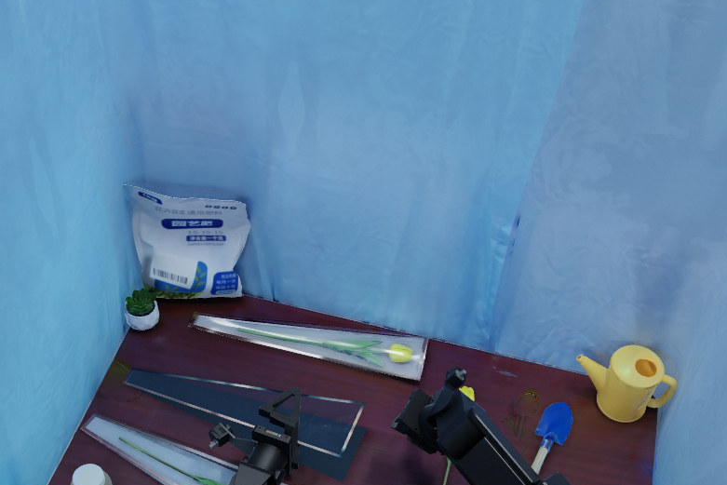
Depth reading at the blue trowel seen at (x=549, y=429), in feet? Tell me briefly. Estimated at 6.1 feet.
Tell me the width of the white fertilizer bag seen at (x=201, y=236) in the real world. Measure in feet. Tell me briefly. Probably around 0.6 feet.
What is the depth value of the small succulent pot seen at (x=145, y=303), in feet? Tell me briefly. Somewhere near 6.0 feet.
